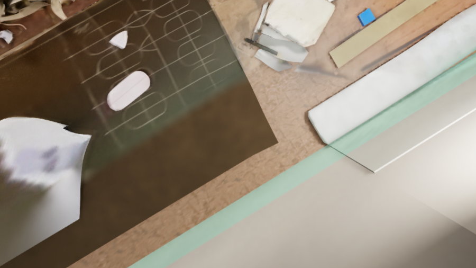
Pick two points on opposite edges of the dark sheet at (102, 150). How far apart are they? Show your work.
Physical size ≈ 86.4 cm
Opposite edges: (36, 38), (144, 220)
Apparent size = √((144 − 36)² + (220 − 38)²) = 212 px
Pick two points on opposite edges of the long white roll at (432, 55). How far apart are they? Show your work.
Physical size ≈ 16.3 cm
Opposite edges: (422, 39), (443, 71)
Apparent size = √((443 − 422)² + (71 − 39)²) = 38 px
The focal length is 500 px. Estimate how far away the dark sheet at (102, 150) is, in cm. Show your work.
Depth = focal length × physical size ÷ apparent size = 500 × 86.4 ÷ 212 = 203.8 cm
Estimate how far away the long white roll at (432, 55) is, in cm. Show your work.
Depth = focal length × physical size ÷ apparent size = 500 × 16.3 ÷ 38 = 214.5 cm
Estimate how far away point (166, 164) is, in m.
2.060
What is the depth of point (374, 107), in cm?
207.8
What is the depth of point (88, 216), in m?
2.029
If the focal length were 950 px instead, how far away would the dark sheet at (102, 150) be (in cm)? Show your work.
Depth = focal length × physical size ÷ apparent size = 950 × 86.4 ÷ 212 = 387.2 cm
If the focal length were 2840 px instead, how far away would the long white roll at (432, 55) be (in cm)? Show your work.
Depth = focal length × physical size ÷ apparent size = 2840 × 16.3 ÷ 38 = 1218.2 cm
